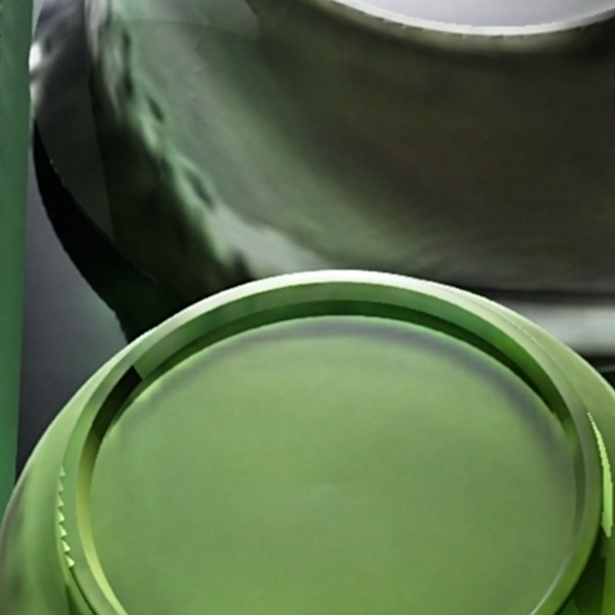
the spot at x=390, y=337 z-depth - 0.147 m.
the green bowl near x=261, y=597 camera distance - 0.126 m.
farther from viewpoint the spot at x=600, y=301 vs the spot at x=213, y=353 - The spot at x=600, y=301.
the spot at x=248, y=188 range from camera - 0.196 m.
distance from camera to the spot at x=120, y=185 - 0.213 m.
the spot at x=605, y=95 depth - 0.187 m.
